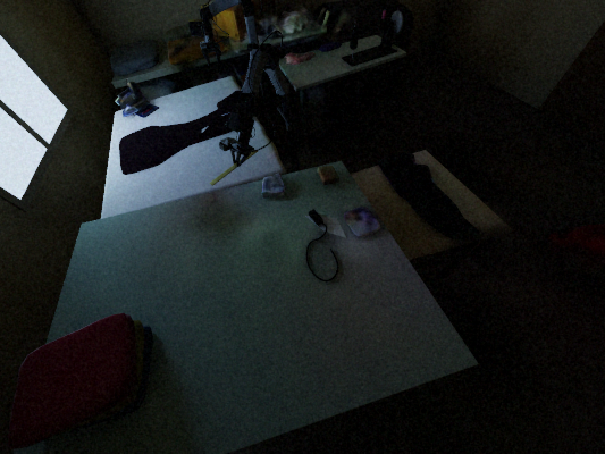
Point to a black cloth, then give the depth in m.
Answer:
[444, 218], 1.143 m

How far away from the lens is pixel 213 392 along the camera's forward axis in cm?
66.6

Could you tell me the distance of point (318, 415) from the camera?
2.088ft

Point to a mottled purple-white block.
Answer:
(368, 225)

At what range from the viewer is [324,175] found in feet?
3.629

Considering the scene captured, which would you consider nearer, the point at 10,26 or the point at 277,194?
the point at 277,194

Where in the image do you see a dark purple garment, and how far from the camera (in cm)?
[143,142], 139.3 cm

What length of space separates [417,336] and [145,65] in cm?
262.2

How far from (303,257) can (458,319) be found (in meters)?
1.218

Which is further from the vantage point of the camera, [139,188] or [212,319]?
[139,188]

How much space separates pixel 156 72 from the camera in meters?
1.938

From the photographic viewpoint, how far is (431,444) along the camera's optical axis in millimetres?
1237

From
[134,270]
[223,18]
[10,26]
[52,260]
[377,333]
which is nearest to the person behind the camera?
[377,333]

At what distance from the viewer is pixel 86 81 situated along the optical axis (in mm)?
1873

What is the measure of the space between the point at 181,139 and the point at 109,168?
426mm

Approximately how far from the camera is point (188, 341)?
744 mm

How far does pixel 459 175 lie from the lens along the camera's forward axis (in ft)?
7.235

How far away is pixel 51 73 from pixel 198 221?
5.491 feet

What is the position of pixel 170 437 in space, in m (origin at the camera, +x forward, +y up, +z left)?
(0.610, -0.552, 0.348)

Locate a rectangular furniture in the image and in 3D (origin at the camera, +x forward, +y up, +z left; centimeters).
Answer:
(419, 243), at (111.1, -7.2, -50.4)

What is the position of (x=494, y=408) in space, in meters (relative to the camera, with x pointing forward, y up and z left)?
(1.308, -0.912, -0.955)
